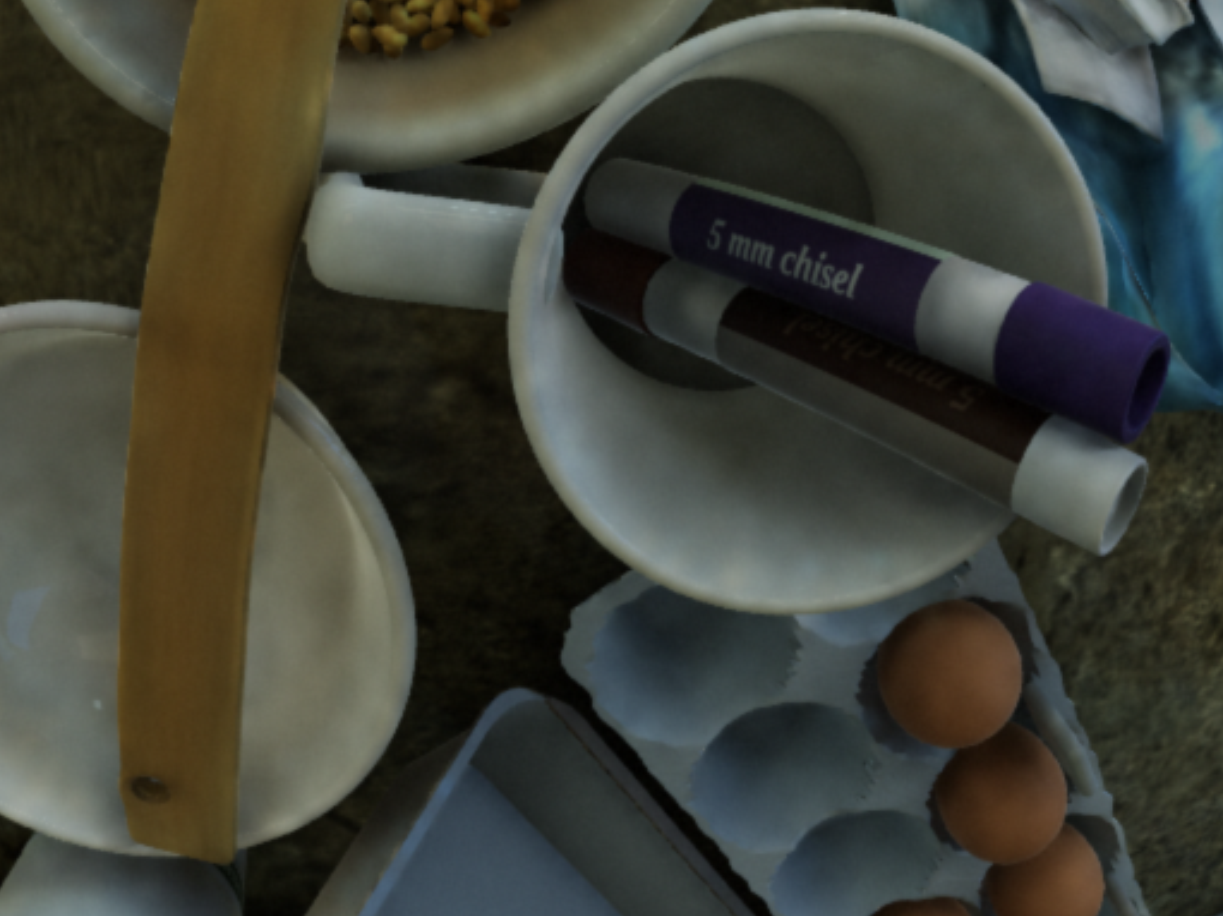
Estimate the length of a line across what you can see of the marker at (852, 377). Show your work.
Actual size ≈ 1.6 cm
Opposite edges: (832, 419), (873, 335)
Size in the image = √((873 - 832)² + (419 - 335)²) = 93 px
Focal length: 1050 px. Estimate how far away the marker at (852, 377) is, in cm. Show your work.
Depth = focal length × actual size / size in the image = 1050 × 1.6 / 93 = 18.1 cm
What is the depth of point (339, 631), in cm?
23.4
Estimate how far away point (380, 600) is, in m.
0.20
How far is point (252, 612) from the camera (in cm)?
25.2
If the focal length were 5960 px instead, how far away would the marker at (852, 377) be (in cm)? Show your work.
Depth = focal length × actual size / size in the image = 5960 × 1.6 / 93 = 102.5 cm
